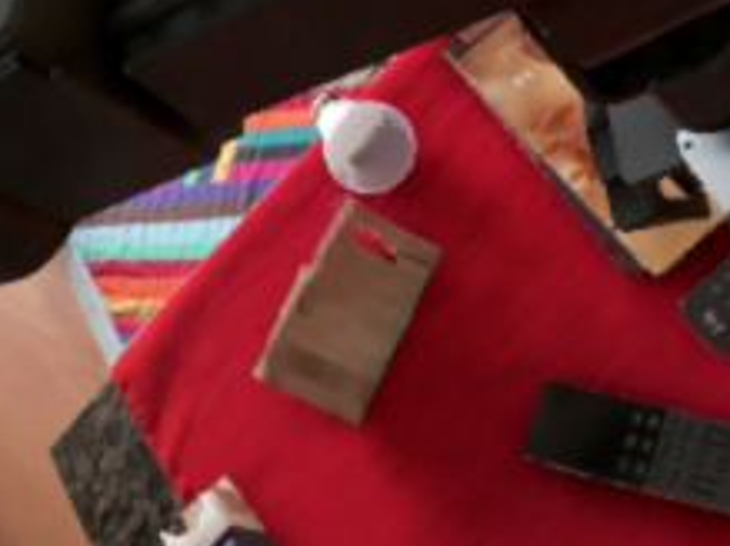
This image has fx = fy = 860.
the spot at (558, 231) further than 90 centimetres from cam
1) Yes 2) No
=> 2) No
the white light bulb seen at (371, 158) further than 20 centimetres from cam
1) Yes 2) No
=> 1) Yes
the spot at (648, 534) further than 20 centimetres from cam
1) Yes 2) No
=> 1) Yes
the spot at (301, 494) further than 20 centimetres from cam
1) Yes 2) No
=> 1) Yes
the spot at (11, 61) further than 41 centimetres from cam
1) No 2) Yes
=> 1) No
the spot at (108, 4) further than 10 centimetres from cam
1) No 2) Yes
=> 2) Yes
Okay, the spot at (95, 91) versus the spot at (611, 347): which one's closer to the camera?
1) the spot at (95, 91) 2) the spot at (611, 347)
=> 1) the spot at (95, 91)
